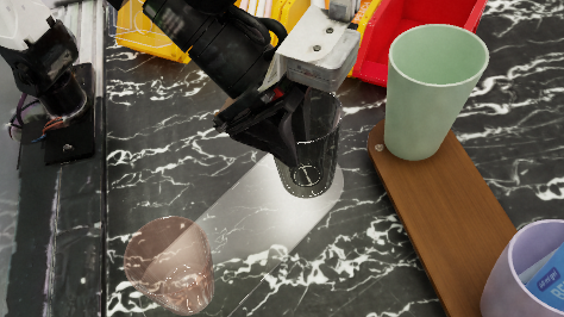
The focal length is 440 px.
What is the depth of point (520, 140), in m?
0.53
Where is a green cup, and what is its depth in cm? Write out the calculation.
Position in the image: (421, 91)
Endpoints: (387, 66), (460, 109)
Apparent size = sqrt((460 - 387)^2 + (109 - 66)^2) = 85 px
Physical size ≈ 8.4 cm
Depth = focal length * physical size / apparent size = 440 * 8.4 / 85 = 43.5 cm
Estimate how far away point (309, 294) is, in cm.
47.3
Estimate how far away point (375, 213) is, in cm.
51.1
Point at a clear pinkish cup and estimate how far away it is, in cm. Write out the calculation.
Position in the image: (164, 243)
Endpoints: (133, 234), (215, 289)
Apparent size = sqrt((215 - 133)^2 + (289 - 234)^2) = 99 px
Physical size ≈ 10.1 cm
Depth = focal length * physical size / apparent size = 440 * 10.1 / 99 = 44.9 cm
